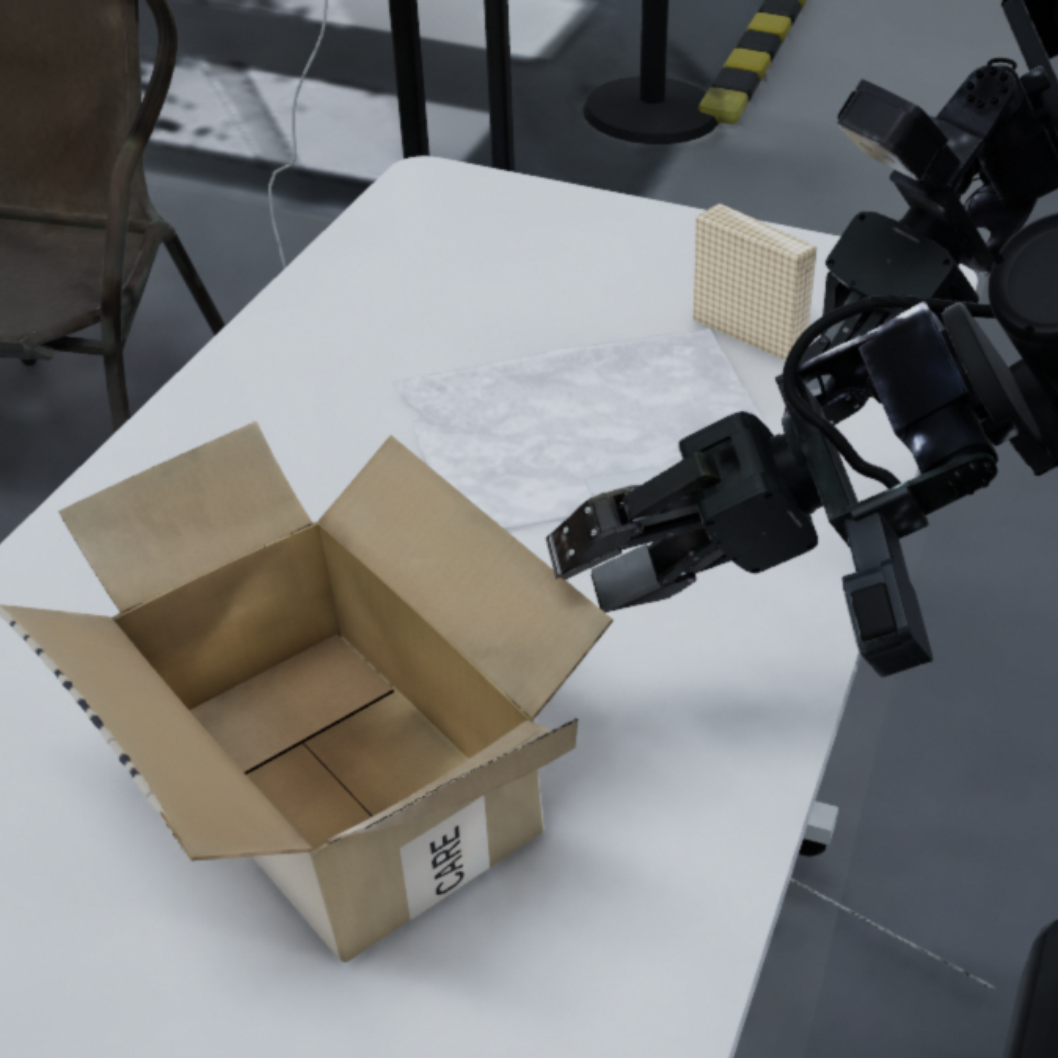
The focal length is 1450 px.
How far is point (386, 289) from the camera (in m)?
1.284
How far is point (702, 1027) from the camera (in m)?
0.773
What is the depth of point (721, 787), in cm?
89.4
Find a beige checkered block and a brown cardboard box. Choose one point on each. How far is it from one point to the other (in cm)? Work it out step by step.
Beige checkered block: pixel (757, 262), depth ≈ 119.4 cm
Brown cardboard box: pixel (239, 609), depth ≈ 89.2 cm
Difference in the image plane ≈ 43.1 cm
Depth difference = 119.4 − 89.2 = 30.2 cm
Total distance = √(difference in the image plane² + depth difference²) = √(43.1² + 30.2²) = 52.6 cm
